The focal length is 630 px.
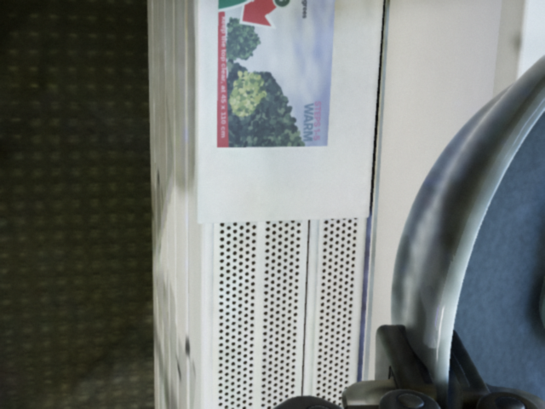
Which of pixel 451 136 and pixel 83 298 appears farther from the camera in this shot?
pixel 83 298

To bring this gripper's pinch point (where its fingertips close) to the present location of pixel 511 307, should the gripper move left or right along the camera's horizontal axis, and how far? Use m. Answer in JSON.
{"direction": "right", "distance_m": 0.039}

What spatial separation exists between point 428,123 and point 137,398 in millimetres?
865

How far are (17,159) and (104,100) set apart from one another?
0.16m

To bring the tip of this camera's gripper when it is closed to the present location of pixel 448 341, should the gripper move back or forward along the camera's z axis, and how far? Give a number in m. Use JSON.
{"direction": "back", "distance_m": 0.031}

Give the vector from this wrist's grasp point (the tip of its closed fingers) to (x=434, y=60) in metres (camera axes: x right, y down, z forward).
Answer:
(0.057, -0.123, 0.199)

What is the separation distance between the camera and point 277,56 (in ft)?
1.33

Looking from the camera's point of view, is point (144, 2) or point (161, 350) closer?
point (161, 350)

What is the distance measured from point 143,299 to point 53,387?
0.675 ft

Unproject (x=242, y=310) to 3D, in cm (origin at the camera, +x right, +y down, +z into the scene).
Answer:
(-2.1, 7.3, 43.8)

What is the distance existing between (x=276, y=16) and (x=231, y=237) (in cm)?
14.6

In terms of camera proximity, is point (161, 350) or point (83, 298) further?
point (83, 298)

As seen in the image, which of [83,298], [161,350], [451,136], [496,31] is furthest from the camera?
[83,298]

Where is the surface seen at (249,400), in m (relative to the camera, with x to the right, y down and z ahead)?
(-0.017, 0.141, 0.454)

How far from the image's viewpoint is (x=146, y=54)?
964mm

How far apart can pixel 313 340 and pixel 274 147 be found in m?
0.14

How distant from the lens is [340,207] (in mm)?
439

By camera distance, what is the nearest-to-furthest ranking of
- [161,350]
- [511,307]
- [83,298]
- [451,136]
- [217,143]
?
[511,307]
[451,136]
[217,143]
[161,350]
[83,298]

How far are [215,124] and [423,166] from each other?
132 mm

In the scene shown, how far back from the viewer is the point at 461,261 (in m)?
0.13

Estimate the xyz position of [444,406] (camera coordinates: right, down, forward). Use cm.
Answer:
(3.7, 4.3, 13.7)

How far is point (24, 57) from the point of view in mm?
924

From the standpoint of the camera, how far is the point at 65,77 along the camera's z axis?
943 millimetres

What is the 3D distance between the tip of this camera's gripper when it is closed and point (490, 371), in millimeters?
50

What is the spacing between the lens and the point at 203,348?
43.7cm

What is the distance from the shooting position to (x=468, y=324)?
7.73 inches

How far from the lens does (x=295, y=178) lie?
16.78 inches
